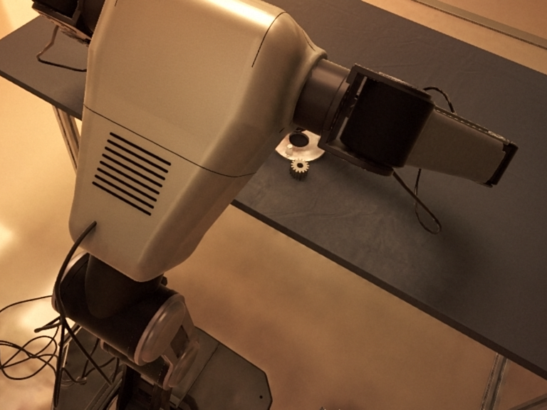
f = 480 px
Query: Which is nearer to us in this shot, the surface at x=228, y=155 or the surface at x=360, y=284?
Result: The surface at x=228, y=155.
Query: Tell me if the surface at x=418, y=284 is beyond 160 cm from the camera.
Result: No.
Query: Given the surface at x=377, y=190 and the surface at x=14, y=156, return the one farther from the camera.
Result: The surface at x=14, y=156.
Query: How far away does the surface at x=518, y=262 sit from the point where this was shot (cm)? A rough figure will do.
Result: About 107 cm.
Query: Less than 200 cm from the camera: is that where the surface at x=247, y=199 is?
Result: Yes.
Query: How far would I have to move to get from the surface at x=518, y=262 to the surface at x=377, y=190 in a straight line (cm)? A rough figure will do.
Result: About 33 cm.
